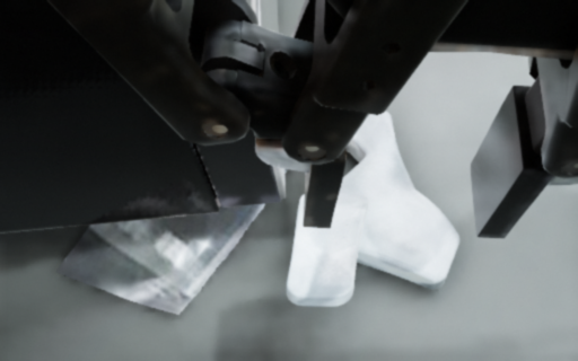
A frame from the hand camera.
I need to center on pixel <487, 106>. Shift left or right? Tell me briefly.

right

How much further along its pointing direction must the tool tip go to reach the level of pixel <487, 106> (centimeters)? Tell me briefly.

Looks like 8.6 cm.

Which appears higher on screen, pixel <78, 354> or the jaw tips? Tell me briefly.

The jaw tips are higher in the photo.

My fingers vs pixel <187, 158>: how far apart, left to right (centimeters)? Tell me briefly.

6.1 cm left, roughly.

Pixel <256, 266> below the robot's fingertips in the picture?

Yes.

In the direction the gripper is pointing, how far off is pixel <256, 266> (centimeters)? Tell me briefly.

9.1 cm or so.

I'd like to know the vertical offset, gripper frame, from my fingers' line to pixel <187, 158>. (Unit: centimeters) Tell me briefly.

Nudge it 2.7 cm up.

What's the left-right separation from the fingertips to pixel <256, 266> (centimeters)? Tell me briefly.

4.0 cm left, roughly.

